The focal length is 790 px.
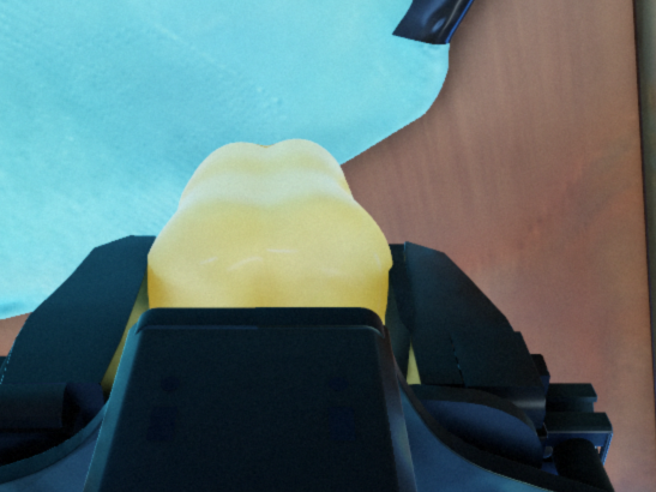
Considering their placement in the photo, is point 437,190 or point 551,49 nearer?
point 551,49

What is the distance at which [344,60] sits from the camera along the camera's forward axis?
0.210m

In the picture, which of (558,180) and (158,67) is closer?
(158,67)

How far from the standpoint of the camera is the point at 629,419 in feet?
0.931

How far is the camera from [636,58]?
0.215 meters

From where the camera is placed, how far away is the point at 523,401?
10.8 cm

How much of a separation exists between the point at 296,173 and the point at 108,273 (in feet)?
0.137

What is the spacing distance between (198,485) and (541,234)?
0.195 meters

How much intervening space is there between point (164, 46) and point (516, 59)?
0.094 metres

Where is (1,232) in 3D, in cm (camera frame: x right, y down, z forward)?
(-9.8, -0.4, 23.2)

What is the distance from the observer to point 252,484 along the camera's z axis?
0.064 m

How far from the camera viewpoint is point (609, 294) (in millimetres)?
255

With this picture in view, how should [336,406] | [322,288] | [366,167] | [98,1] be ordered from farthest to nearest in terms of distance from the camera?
[366,167] > [98,1] > [322,288] > [336,406]

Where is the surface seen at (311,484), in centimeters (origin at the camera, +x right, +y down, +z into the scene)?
(-0.1, 1.9, 6.4)

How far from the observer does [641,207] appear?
239 millimetres

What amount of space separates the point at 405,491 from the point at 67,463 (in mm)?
45

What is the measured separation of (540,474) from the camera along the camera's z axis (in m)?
0.098

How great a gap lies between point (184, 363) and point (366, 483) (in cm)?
2.3

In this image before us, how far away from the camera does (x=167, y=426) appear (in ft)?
0.228

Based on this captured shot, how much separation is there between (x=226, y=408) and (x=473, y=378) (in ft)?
0.158

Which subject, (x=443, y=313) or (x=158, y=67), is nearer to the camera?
(x=443, y=313)

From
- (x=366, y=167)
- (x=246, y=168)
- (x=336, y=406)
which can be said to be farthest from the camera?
(x=366, y=167)

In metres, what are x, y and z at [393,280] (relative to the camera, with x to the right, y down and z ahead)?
(0.011, 0.006, 0.135)
